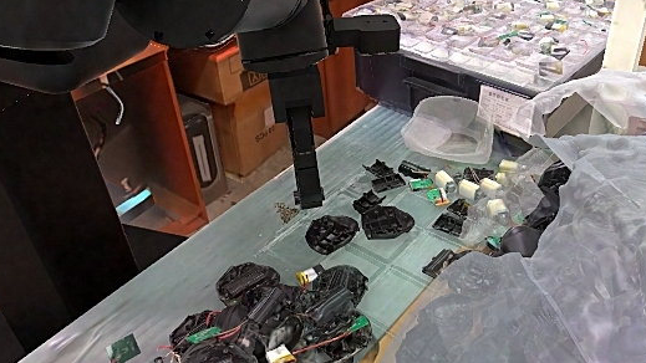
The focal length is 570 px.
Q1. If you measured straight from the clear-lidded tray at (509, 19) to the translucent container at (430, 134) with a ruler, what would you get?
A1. I'd say 260 millimeters.

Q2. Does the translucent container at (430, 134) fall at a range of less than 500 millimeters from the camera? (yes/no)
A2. no

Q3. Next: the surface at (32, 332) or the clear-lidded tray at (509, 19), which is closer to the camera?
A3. Should be the clear-lidded tray at (509, 19).

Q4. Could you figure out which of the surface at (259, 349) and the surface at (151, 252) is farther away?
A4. The more distant is the surface at (151, 252).

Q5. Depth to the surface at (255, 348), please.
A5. I'd say 494 millimeters.

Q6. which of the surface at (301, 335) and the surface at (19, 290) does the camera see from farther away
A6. The surface at (19, 290) is more distant.

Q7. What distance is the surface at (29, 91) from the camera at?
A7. It's roughly 765 millimeters from the lens.

